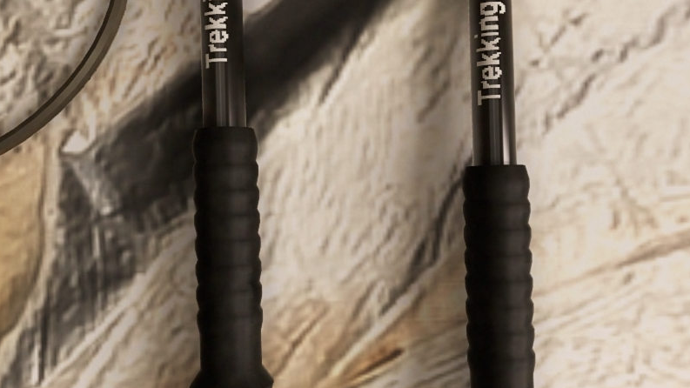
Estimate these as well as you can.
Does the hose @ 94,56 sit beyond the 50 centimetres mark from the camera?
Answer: no
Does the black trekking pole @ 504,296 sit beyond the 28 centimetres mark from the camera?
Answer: no
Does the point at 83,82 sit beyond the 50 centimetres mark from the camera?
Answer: no
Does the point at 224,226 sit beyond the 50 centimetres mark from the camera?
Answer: no
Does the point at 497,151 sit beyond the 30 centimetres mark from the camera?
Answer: no
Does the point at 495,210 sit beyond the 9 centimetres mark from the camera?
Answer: yes
